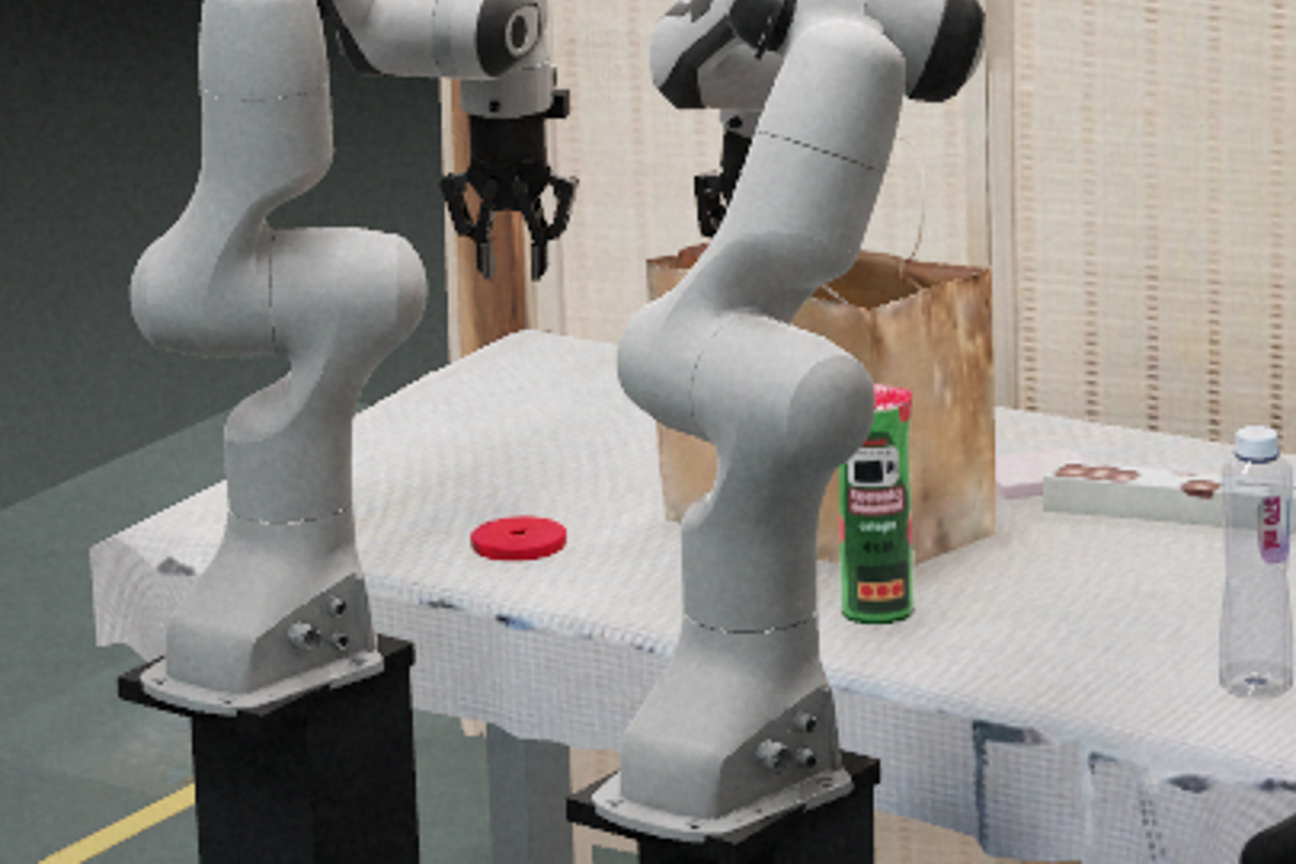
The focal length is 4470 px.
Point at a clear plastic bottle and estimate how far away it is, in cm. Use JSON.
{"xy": [1262, 488], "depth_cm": 376.7}
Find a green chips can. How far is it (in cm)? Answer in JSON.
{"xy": [865, 504], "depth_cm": 398.5}
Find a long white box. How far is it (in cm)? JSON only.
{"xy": [1169, 494], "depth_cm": 424.7}
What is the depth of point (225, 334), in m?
3.85
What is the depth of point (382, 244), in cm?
385.8
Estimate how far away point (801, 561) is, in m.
3.59
